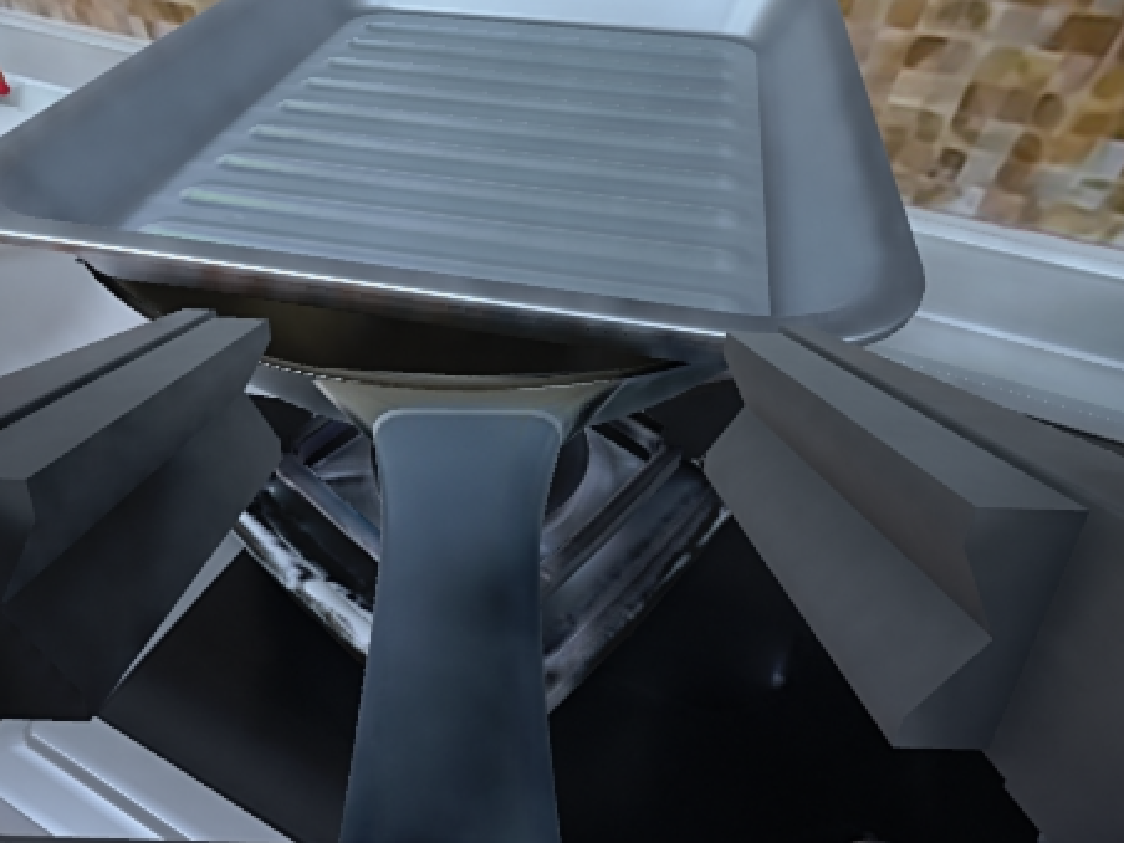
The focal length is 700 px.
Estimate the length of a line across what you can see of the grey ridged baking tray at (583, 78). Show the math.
True span ≈ 29.5 cm
Opposite edges: (29, 117), (892, 175)
Apparent span = √((892 − 29)² + (175 − 117)²) = 865 px
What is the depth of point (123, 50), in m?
0.715
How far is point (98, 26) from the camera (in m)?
0.731
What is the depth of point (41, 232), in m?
0.197
